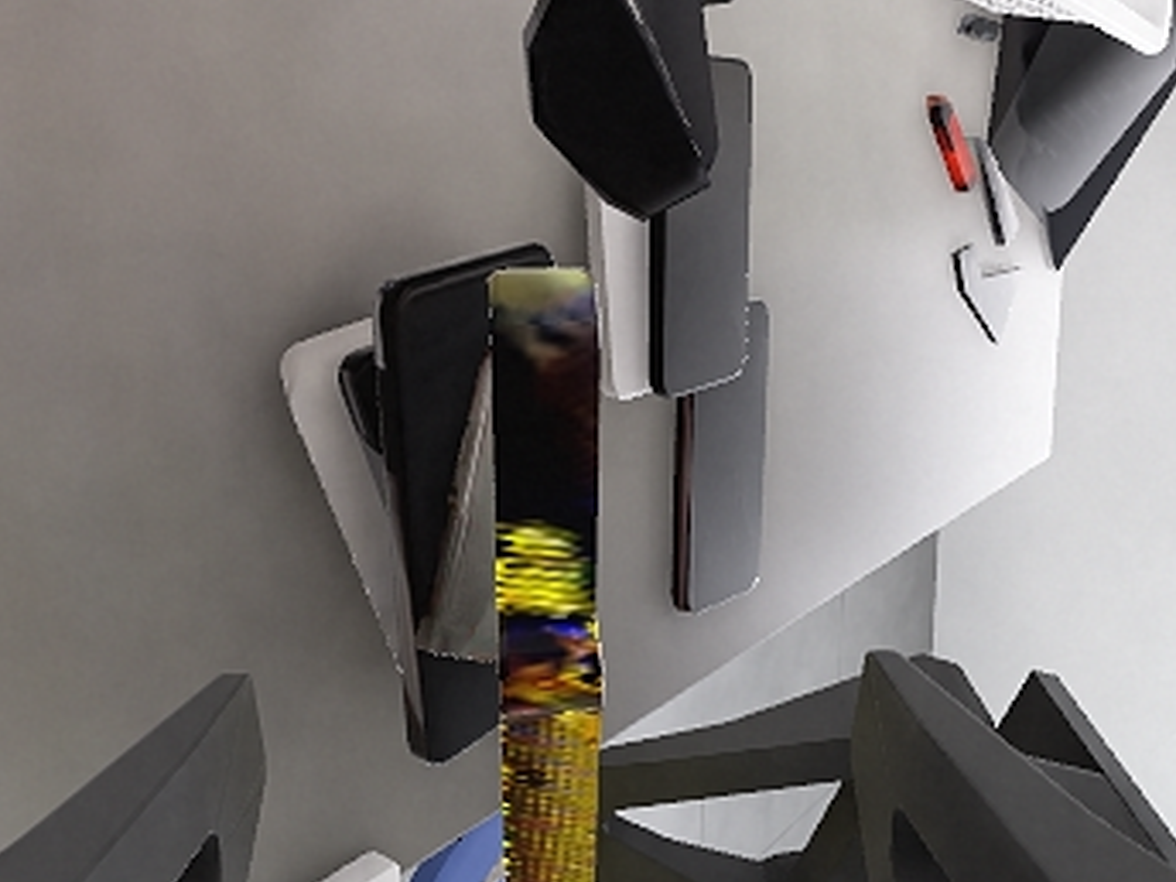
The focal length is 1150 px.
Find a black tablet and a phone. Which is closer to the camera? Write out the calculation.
Black tablet: pixel (452, 709), depth ~ 38.1 cm
Phone: pixel (723, 514), depth ~ 57.8 cm
Comparison: 38.1 < 57.8
Closer: black tablet
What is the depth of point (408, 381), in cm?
34.6
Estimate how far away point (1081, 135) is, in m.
0.946
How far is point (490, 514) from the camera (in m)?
0.377
